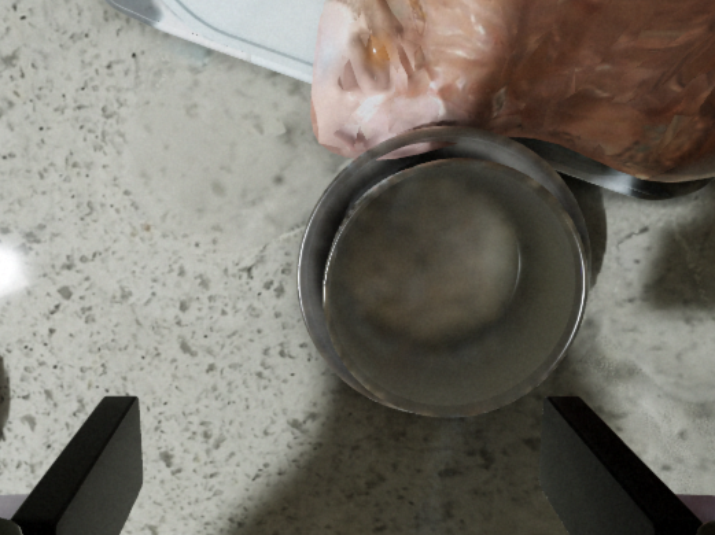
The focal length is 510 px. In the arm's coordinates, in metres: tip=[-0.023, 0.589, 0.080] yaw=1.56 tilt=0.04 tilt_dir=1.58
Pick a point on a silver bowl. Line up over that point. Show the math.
Silver bowl: at (442, 283)
Spot straight below the gripper: (315, 269)
Error right in the picture ≈ 0.063 m
Error up in the picture ≈ -0.008 m
Picture right, in the arm's axes = (cos(yaw), sin(yaw)) = (cos(1.56), sin(1.56)) = (0.011, 1.000)
Picture up, in the arm's axes = (-sin(yaw), cos(yaw)) = (-1.000, 0.011)
Move = error right × picture right + error up × picture up = 0.063 × (0.011, 1.000) + (-0.008) × (-1.000, 0.011) = (0.009, 0.063) m
Goal = tip + move = (-0.023, 0.589) + (0.009, 0.063) = (-0.014, 0.652) m
Length of the move = √(0.009² + 0.063²) = 0.064 m
Lined up before the move (within 0.02 m)? 0.064 ≥ 0.02, so no
